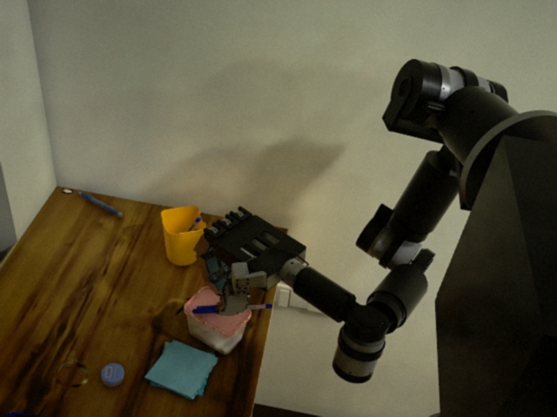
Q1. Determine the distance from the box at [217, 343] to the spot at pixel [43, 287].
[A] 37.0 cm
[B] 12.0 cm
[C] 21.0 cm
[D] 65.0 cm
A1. [A]

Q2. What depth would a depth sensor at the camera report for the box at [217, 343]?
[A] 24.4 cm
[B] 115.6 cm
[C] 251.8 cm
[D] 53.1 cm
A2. [B]

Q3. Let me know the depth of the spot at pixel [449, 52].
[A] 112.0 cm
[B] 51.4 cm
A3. [A]

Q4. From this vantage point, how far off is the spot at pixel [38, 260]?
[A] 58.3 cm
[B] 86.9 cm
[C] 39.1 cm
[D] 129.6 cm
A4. [D]

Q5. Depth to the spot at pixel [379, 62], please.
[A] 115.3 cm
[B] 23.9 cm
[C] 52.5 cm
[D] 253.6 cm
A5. [A]

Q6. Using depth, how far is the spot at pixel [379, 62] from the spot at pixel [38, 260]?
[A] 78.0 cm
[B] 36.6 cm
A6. [A]

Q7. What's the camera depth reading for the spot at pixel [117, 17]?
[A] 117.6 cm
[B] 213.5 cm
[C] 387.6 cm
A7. [A]

